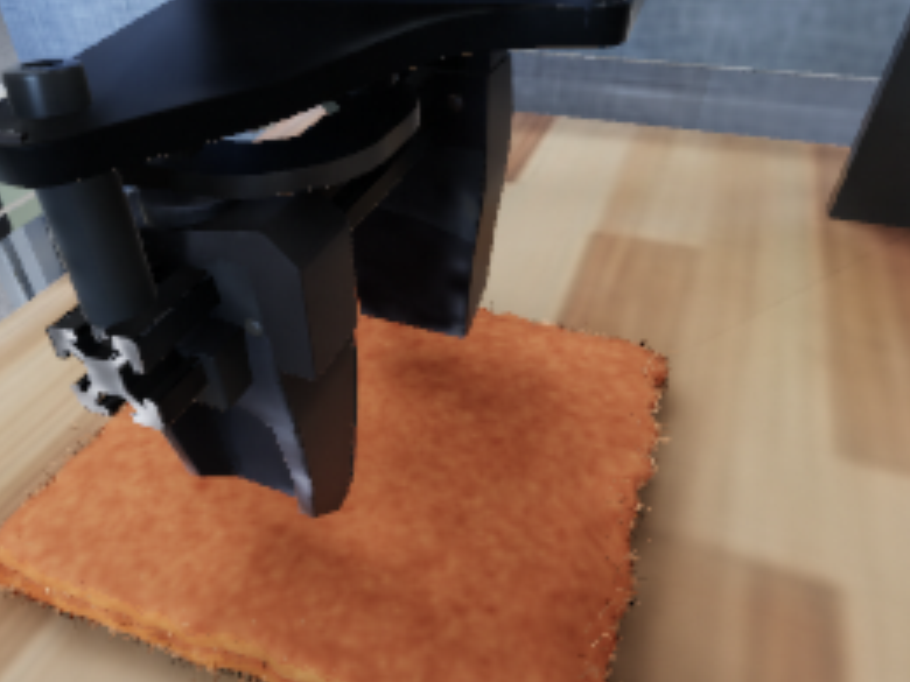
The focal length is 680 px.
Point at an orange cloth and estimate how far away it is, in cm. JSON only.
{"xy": [372, 606], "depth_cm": 10.1}
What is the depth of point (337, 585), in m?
0.10
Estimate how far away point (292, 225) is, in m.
0.06
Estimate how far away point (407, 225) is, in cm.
12.4
